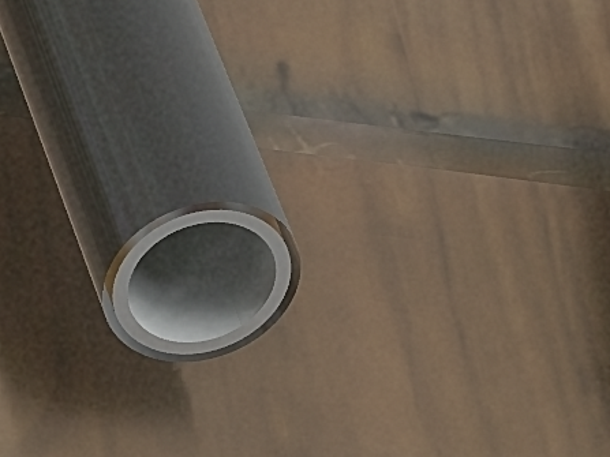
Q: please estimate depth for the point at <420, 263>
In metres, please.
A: It's 1.49 m away.
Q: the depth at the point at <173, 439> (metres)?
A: 1.42 m, roughly.
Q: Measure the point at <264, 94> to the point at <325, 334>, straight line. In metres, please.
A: Looks like 0.09 m.
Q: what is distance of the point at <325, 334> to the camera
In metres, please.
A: The depth is 1.46 m.
